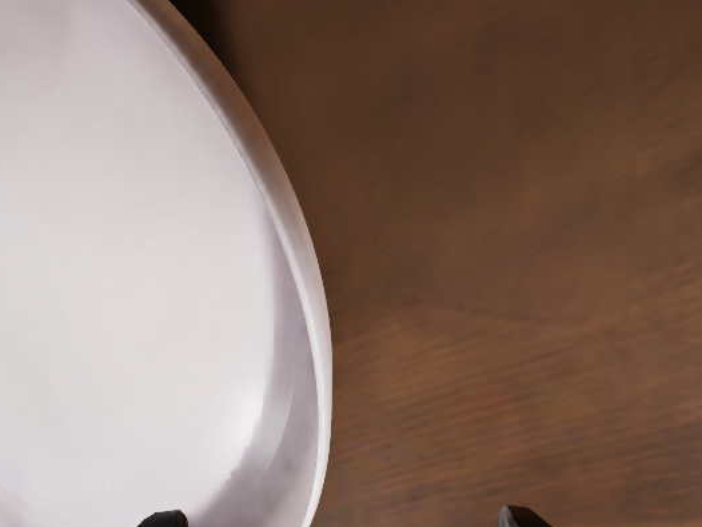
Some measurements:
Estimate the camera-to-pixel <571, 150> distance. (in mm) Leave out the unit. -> 175
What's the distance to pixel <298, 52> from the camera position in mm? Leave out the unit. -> 184
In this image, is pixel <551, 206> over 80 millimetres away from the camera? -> Yep
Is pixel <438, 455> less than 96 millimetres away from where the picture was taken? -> Nope
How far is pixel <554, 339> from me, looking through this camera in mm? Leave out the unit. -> 190
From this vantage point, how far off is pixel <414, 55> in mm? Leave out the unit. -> 177
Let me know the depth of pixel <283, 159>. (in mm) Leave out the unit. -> 193
